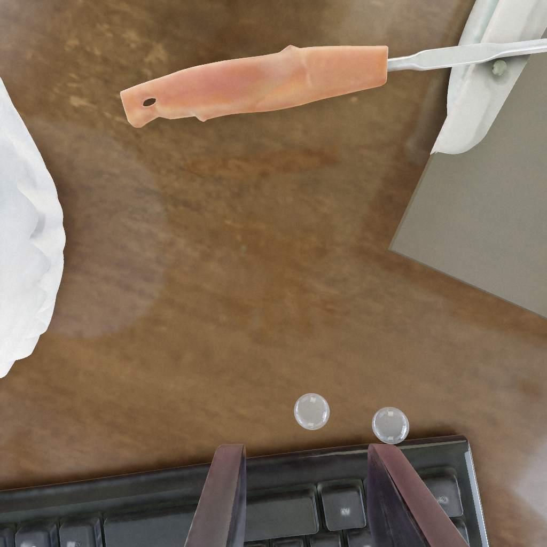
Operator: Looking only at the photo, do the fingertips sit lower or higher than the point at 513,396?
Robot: lower
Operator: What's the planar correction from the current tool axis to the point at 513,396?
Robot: right 0.123 m, then down 0.018 m
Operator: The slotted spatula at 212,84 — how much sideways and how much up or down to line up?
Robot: left 0.030 m, then up 0.120 m
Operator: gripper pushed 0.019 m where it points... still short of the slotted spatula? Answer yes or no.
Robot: yes
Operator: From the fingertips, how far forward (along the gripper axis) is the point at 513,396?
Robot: 0.077 m
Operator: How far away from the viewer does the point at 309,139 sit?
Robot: 0.138 m
